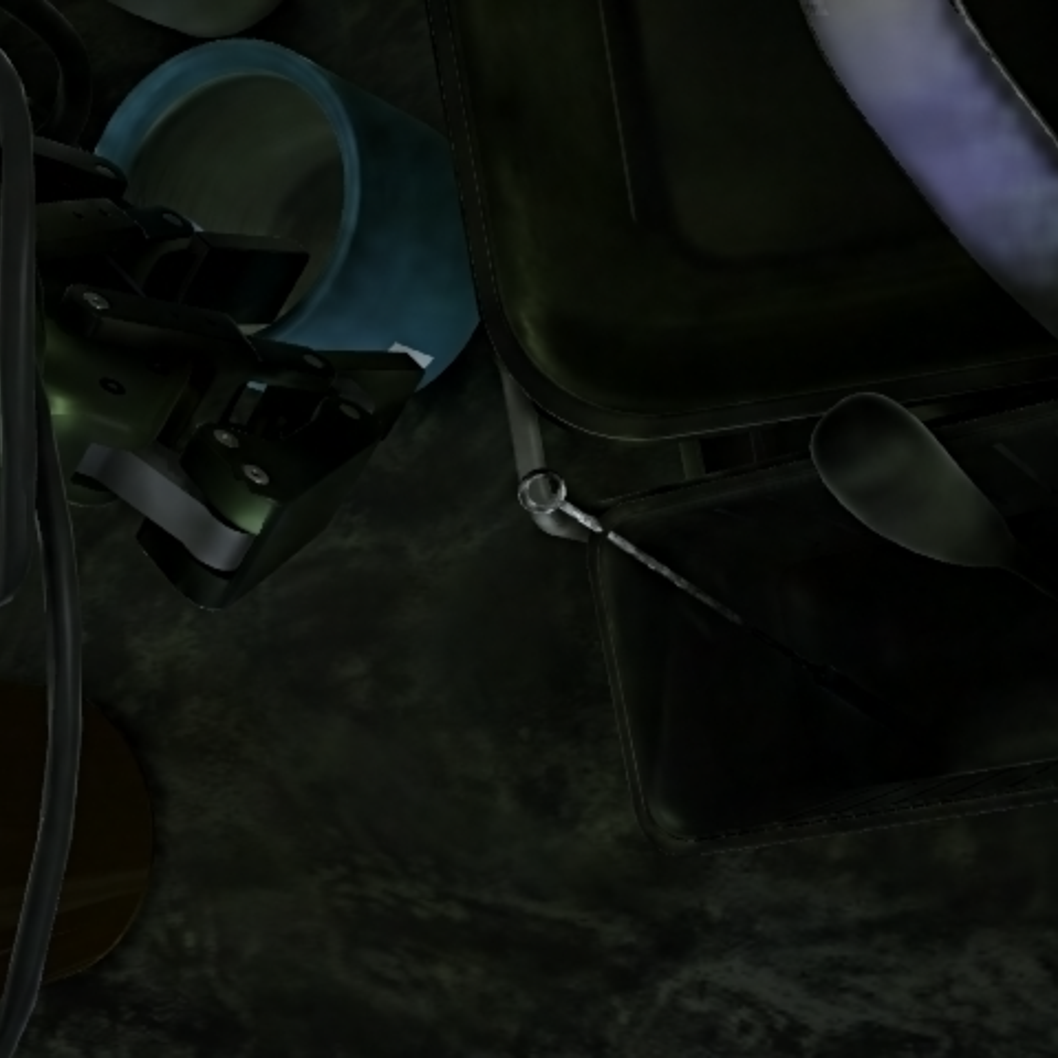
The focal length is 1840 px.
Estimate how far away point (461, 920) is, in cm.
50.6
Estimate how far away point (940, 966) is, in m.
0.447
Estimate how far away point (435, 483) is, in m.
0.520
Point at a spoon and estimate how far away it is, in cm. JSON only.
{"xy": [882, 477], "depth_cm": 26.5}
